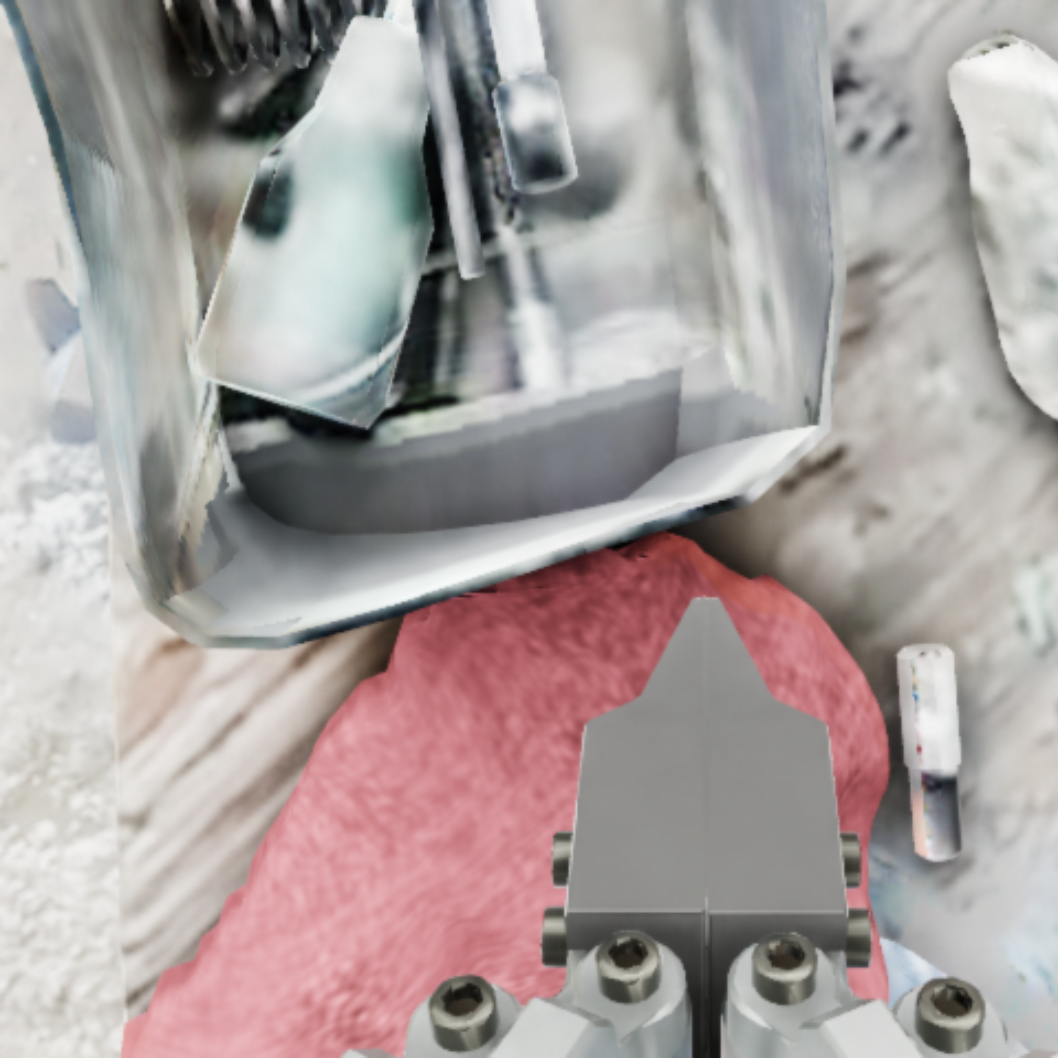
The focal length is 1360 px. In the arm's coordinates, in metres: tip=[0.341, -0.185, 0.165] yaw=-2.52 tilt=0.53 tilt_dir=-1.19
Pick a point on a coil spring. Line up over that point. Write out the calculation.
Coil spring: pixel (281, 18)
Where the gripper would land: (626, 548)
Error right in the image ~ -0.071 m
Error up in the image ~ 0.106 m
Image right, in the arm's axes = (cos(yaw), sin(yaw)) = (cos(-2.52), sin(-2.52)) = (-0.813, -0.582)
Image up, in the arm's axes = (-sin(yaw), cos(yaw)) = (0.582, -0.813)
Move = error right * image right + error up * image up = -0.071 * (-0.813, -0.582) + 0.106 * (0.582, -0.813) = (0.119, -0.045) m
New position = tip + move = (0.341, -0.185) + (0.119, -0.045) = (0.460, -0.230) m
Distance to move = sqrt(0.119**2 + (-0.045)**2) = 0.127 m
Lined up already (within 0.02 m)? 0.127 >= 0.02, so no
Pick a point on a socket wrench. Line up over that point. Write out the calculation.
Socket wrench: pixel (547, 164)
Where the gripper would land: (626, 548)
Error right in the image ~ -0.018 m
Error up in the image ~ 0.081 m
Image right, in the arm's axes = (cos(yaw), sin(yaw)) = (cos(-2.52), sin(-2.52)) = (-0.813, -0.582)
Image up, in the arm's axes = (-sin(yaw), cos(yaw)) = (0.582, -0.813)
Move = error right * image right + error up * image up = -0.018 * (-0.813, -0.582) + 0.081 * (0.582, -0.813) = (0.062, -0.055) m
New position = tip + move = (0.341, -0.185) + (0.062, -0.055) = (0.403, -0.240) m
Distance to move = sqrt(0.062**2 + (-0.055)**2) = 0.083 m
Lined up already (within 0.02 m)? 0.083 >= 0.02, so no
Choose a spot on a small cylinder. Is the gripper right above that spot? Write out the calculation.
Small cylinder: pixel (933, 737)
Where the gripper would land: (626, 548)
Error right in the image ~ 0.069 m
Error up in the image ~ -0.043 m
Image right, in the arm's axes = (cos(yaw), sin(yaw)) = (cos(-2.52), sin(-2.52)) = (-0.813, -0.582)
Image up, in the arm's axes = (-sin(yaw), cos(yaw)) = (0.582, -0.813)
Move = error right * image right + error up * image up = 0.069 * (-0.813, -0.582) + (-0.043) * (0.582, -0.813) = (-0.081, -0.005) m
New position = tip + move = (0.341, -0.185) + (-0.081, -0.005) = (0.260, -0.190) m
Distance to move = sqrt((-0.081)**2 + (-0.005)**2) = 0.081 m
Lined up (within 0.02 m)? 0.081 >= 0.02, so no
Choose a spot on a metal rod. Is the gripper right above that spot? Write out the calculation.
Metal rod: pixel (422, 12)
Where the gripper would land: (626, 548)
Error right in the image ~ -0.043 m
Error up in the image ~ 0.106 m
Image right, in the arm's axes = (cos(yaw), sin(yaw)) = (cos(-2.52), sin(-2.52)) = (-0.813, -0.582)
Image up, in the arm's axes = (-sin(yaw), cos(yaw)) = (0.582, -0.813)
Move = error right * image right + error up * image up = -0.043 * (-0.813, -0.582) + 0.106 * (0.582, -0.813) = (0.097, -0.061) m
New position = tip + move = (0.341, -0.185) + (0.097, -0.061) = (0.438, -0.246) m
Distance to move = sqrt(0.097**2 + (-0.061)**2) = 0.115 m
Lined up (within 0.02 m)? 0.115 >= 0.02, so no
